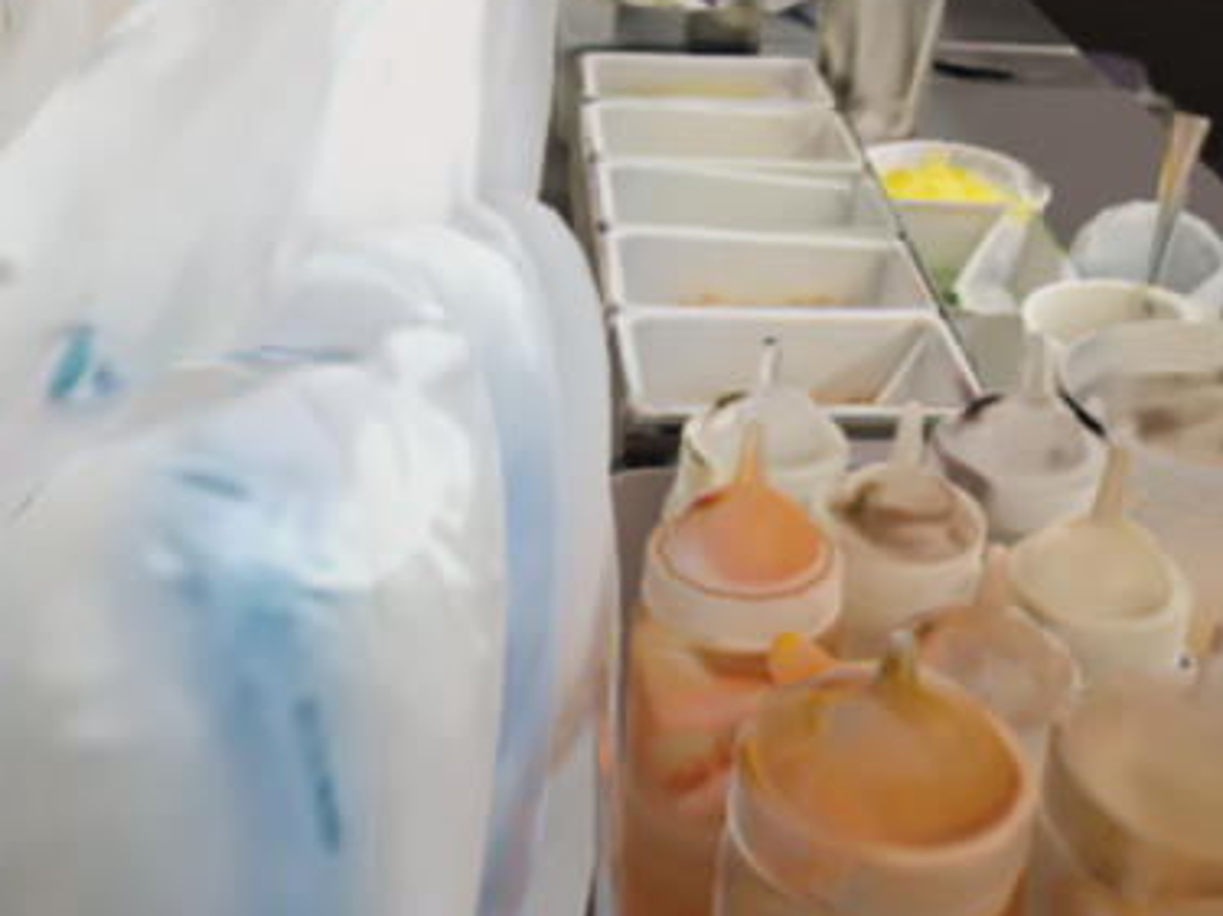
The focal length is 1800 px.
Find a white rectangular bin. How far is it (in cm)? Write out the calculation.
Location: (728, 278)
Edges: (607, 270), (919, 273)
Size in pixels = √((919 - 607)² + (273 - 270)²) = 312 px
Actual size ≈ 14.0 cm
Distance = focal length × actual size / size in pixels = 1800 × 14.0 / 312 = 80.8 cm
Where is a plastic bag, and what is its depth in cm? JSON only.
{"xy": [190, 911], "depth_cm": 27.6}
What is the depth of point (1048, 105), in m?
1.325
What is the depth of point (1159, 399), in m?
0.737
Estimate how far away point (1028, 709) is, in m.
0.415
